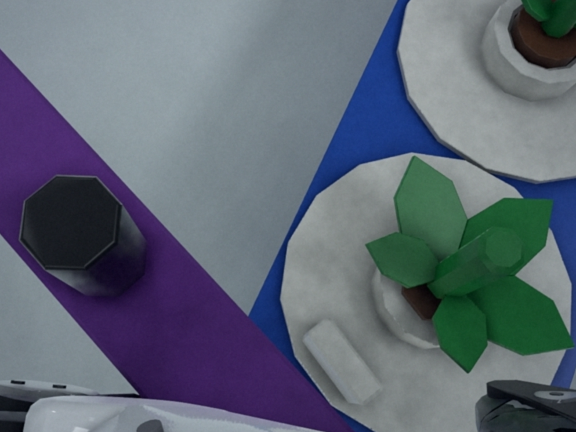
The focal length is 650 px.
Input: depth from camera for the point at (51, 156)
I need it in inches.
Output: 5.4
Input: Find the depth of the green plant seen at (459, 251). I need it in inches.
Output: 7.2
Input: In terms of distance from the camera, does the point at (55, 240) exceed the point at (482, 253)?
Output: No
Input: Tell me which of the point at (238, 20) and the point at (21, 249) sits nearer to the lens.
Output: point at (21, 249)
Input: Is the gap between the camera and the point at (575, 430) smaller than 6 in?
Output: Yes
Input: Looking at this photo, what's the depth of the point at (558, 124) in inches?
Output: 10.1
